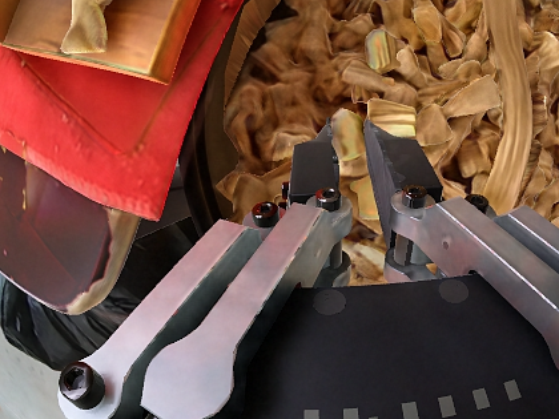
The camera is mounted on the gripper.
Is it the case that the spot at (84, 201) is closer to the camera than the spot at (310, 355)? No.
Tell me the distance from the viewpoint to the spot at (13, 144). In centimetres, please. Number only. 11.5
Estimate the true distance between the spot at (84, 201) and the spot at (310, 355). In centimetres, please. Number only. 11.6
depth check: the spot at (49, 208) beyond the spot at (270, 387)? Yes.
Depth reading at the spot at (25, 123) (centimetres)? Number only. 11.2
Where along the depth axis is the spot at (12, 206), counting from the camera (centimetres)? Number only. 12.8
